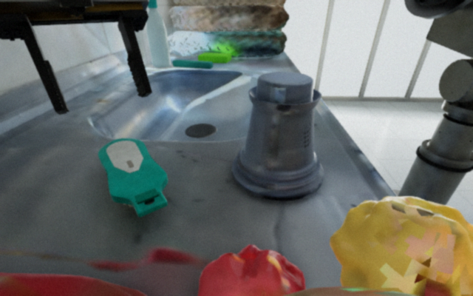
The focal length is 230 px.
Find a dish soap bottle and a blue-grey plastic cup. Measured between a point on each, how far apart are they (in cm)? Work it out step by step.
Dish soap bottle: pixel (160, 52), depth ≈ 75.1 cm
Blue-grey plastic cup: pixel (287, 128), depth ≈ 20.9 cm
Difference in the image plane ≈ 41.0 cm
Depth difference = 75.1 − 20.9 = 54.2 cm
Distance = √(difference in the image plane² + depth difference²) = √(41.0² + 54.2²) = 68.0 cm
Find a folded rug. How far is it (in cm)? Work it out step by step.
Position in the image: (182, 21)
Edge pixels: (172, 19), (288, 17)
Apparent size = √((288 − 172)² + (19 − 17)²) = 116 px
Real size ≈ 47.2 cm
Distance = focal length × real size ÷ apparent size = 230 × 47.2 ÷ 116 = 93.6 cm
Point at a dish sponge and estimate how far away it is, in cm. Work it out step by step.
Position in the image: (204, 55)
Edge pixels: (198, 57), (231, 58)
Apparent size = √((231 − 198)² + (58 − 57)²) = 33 px
Real size ≈ 11.9 cm
Distance = focal length × real size ÷ apparent size = 230 × 11.9 ÷ 33 = 82.9 cm
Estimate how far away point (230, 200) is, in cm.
23.0
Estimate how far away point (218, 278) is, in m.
0.13
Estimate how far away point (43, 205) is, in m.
0.23
